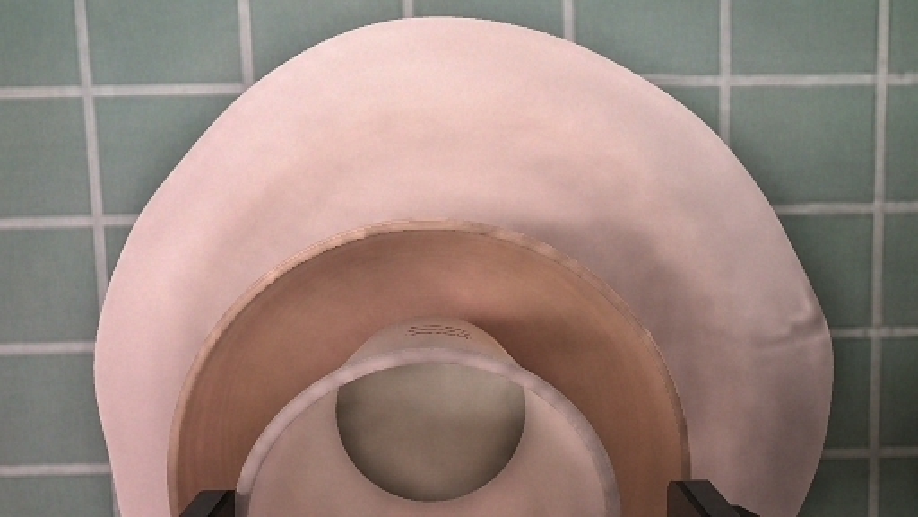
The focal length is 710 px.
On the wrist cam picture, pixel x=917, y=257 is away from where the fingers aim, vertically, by 4.6 cm up.
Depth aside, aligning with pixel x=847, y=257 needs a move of 12.0 cm right and 4.6 cm up.
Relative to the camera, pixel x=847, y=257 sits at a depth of 21.7 cm.
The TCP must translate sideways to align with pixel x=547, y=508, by 2.2 cm right.
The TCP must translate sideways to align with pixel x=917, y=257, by 14.2 cm right.
